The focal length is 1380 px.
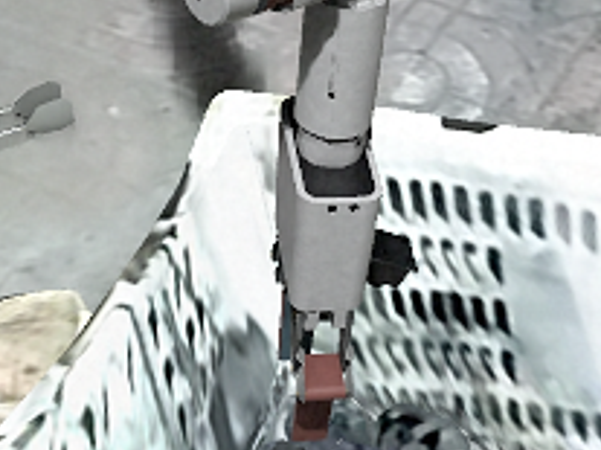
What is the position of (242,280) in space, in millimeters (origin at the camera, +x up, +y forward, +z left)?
(-35, 884, 37)

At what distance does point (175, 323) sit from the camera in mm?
812

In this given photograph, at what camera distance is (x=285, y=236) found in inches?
29.11

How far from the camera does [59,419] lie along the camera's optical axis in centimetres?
71.3

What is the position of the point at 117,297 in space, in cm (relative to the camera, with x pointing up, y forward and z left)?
(-4.0, 76.9, 10.2)

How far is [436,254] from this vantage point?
2.700 feet

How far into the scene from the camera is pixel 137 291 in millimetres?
770

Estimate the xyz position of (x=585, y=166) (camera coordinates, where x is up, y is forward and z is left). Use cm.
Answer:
(3.1, 73.2, -15.1)

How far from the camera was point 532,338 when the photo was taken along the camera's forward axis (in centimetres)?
83.4

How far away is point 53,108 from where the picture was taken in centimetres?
119.1

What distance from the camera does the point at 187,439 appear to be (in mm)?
849

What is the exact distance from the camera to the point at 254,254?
0.891 m
